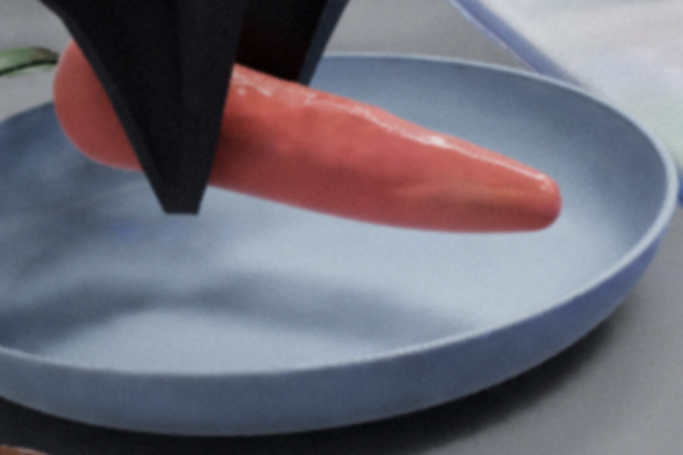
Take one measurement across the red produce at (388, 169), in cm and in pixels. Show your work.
Actual size ~ 2.6 cm
Opposite edges: (375, 225), (402, 118)
Size in pixels = sqrt((402 - 375)**2 + (225 - 118)**2) = 110 px
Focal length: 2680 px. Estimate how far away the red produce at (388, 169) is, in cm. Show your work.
Distance = focal length * actual size / size in pixels = 2680 * 2.6 / 110 = 63.3 cm
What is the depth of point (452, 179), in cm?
61.7
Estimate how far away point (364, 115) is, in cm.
63.3
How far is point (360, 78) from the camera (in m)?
0.75
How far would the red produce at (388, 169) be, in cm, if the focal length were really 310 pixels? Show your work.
Distance = focal length * actual size / size in pixels = 310 * 2.6 / 110 = 7.3 cm
